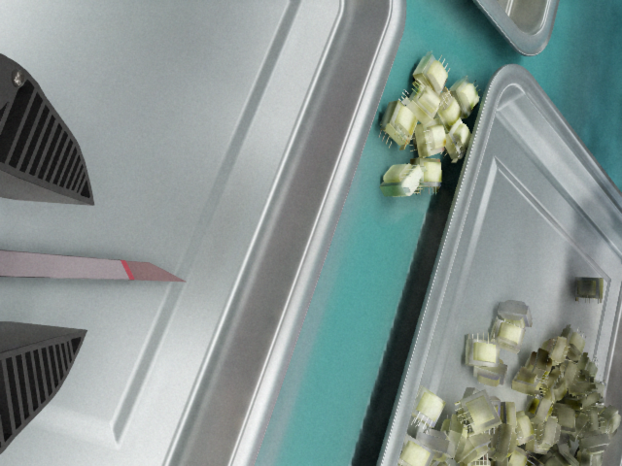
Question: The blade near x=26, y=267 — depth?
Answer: 8.0 in

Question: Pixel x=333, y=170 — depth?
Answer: 10.9 in

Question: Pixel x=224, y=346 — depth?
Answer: 10.1 in

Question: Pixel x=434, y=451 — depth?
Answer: 12.8 in

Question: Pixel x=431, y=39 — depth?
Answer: 14.0 in

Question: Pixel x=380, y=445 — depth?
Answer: 12.9 in

